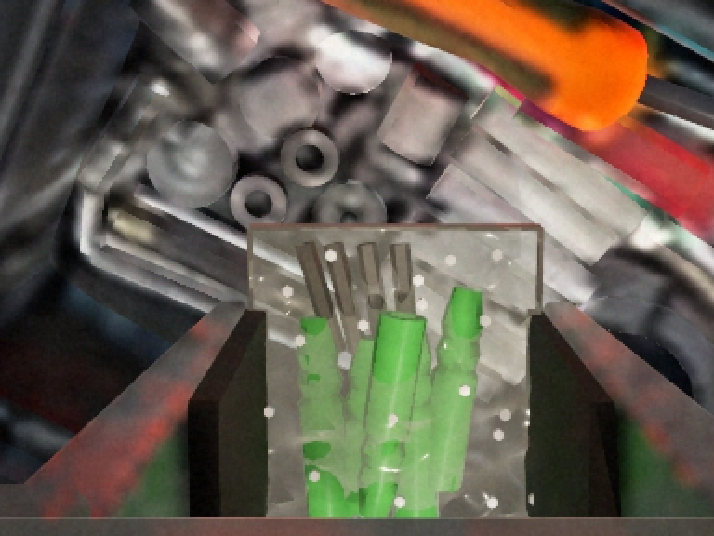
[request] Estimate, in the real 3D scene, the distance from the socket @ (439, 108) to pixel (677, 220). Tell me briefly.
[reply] Approximately 42 mm.
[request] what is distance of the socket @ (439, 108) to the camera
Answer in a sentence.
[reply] Its depth is about 184 mm.
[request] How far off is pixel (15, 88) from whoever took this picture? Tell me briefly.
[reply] Roughly 156 mm from the viewpoint.
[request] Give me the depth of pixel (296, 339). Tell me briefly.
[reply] 153 mm, roughly.
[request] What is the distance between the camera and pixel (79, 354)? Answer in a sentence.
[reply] The depth is 188 mm.
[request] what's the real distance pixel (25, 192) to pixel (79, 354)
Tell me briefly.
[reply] ~29 mm
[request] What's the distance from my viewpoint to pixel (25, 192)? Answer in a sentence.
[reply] It's about 174 mm away.
